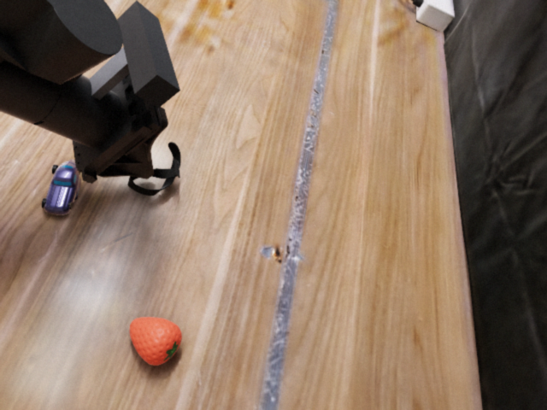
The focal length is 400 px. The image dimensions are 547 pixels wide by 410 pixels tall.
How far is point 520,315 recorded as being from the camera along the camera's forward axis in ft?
1.520

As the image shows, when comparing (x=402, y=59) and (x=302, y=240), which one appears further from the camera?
(x=402, y=59)

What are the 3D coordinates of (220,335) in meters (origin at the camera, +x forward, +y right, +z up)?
(0.419, -0.056, -0.138)

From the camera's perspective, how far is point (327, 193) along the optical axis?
1.846ft

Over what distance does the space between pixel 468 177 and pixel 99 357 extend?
570mm

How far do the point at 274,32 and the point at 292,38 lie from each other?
3.5 centimetres

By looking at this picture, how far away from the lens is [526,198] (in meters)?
0.502

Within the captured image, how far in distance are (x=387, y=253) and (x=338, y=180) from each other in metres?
0.125

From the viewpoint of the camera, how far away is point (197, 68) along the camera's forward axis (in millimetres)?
610

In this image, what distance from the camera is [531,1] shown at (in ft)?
2.003

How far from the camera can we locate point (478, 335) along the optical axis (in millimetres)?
514

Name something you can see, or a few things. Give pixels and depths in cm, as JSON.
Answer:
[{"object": "red strawberry", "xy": [149, 332], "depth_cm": 36.4}, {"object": "purple toy car", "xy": [58, 192], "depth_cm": 43.0}]

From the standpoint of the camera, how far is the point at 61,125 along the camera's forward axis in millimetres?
331

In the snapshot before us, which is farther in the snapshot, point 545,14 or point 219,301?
point 545,14

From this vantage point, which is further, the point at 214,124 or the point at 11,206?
the point at 214,124

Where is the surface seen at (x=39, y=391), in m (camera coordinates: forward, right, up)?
(0.348, -0.206, -0.165)

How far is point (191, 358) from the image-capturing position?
1.310 ft

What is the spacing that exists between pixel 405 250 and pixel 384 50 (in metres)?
0.448
